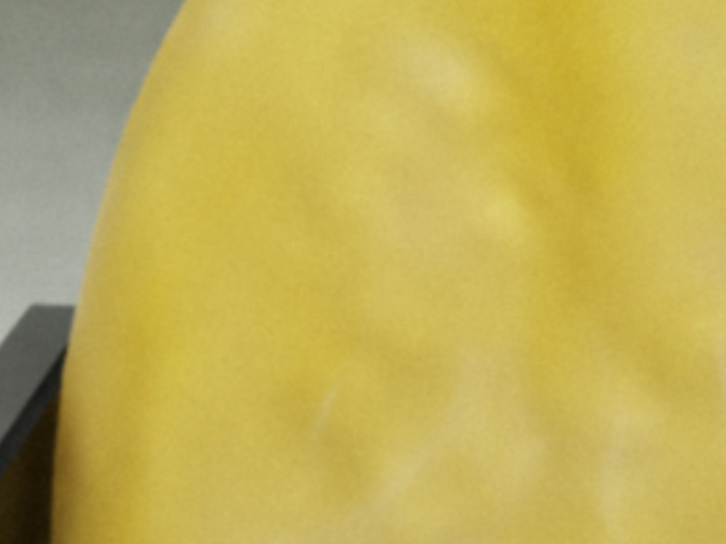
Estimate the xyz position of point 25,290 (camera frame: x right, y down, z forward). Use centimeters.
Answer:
(-6.5, 0.3, 35.9)

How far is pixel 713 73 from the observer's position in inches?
4.90

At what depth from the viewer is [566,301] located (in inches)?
4.75

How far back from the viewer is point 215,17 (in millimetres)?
133

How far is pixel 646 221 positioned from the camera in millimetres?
122

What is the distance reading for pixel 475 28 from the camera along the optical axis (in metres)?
0.129

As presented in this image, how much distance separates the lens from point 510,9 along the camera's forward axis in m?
0.131

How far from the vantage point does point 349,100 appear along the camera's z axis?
0.125 metres

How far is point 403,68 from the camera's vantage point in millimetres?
127

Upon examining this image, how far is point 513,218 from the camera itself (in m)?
0.122

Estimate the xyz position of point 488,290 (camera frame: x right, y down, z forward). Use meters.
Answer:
(0.008, 0.001, 0.121)

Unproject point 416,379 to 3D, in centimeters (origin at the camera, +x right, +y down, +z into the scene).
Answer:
(0.3, 0.7, 11.9)
